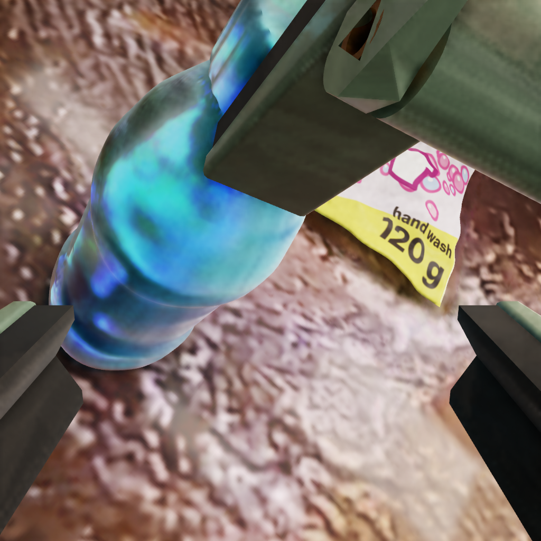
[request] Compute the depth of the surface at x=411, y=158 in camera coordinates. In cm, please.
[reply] Approx. 32.6 cm
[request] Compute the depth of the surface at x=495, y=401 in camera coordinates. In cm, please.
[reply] Approx. 9.9 cm
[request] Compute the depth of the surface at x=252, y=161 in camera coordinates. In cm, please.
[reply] Approx. 9.6 cm
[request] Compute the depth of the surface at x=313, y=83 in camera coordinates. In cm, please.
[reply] Approx. 7.5 cm
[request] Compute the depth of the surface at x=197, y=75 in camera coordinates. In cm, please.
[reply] Approx. 12.0 cm
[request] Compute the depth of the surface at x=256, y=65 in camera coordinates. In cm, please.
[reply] Approx. 9.7 cm
